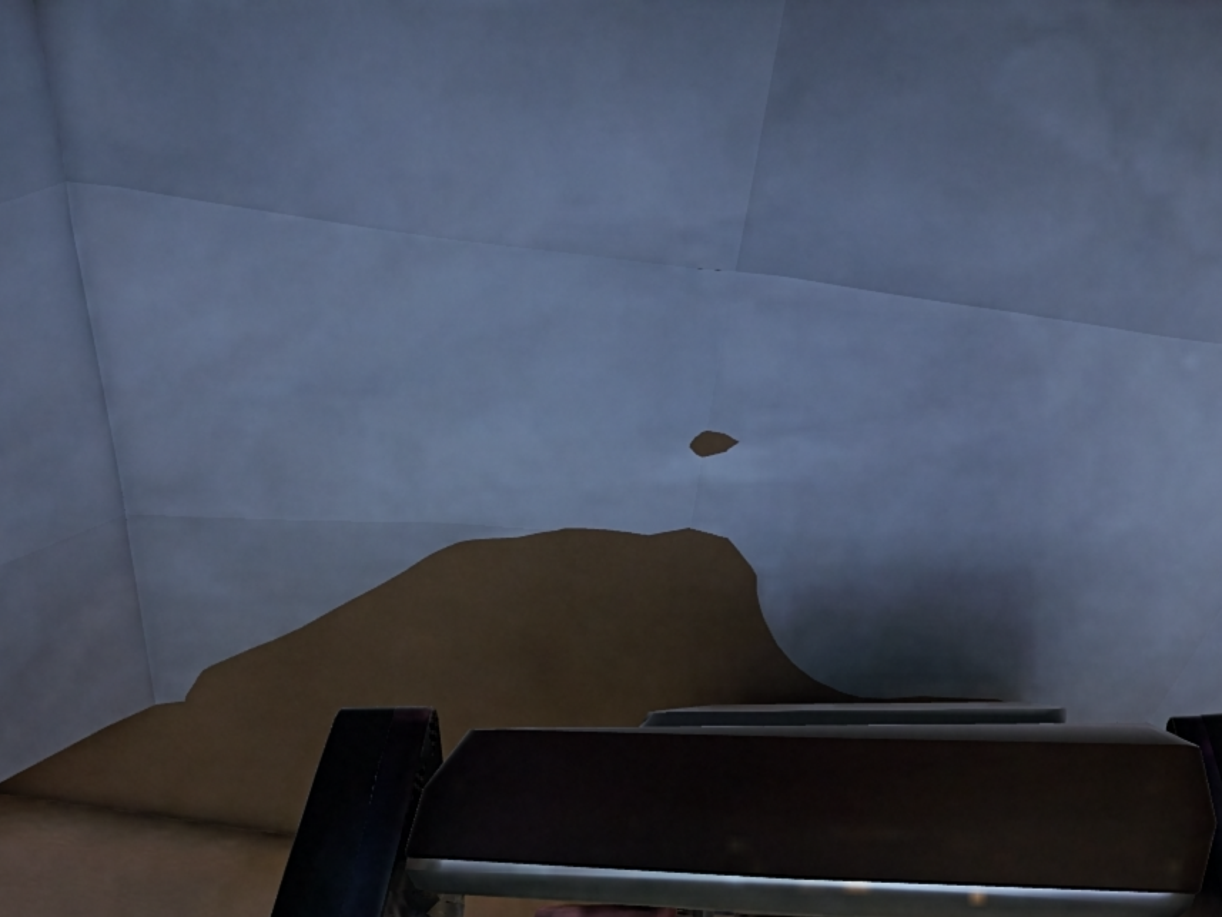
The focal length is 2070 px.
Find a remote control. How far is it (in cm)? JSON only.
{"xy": [954, 802], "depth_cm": 12.7}
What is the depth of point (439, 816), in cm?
13.0
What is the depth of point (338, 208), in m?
0.22
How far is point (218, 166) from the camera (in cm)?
21.4
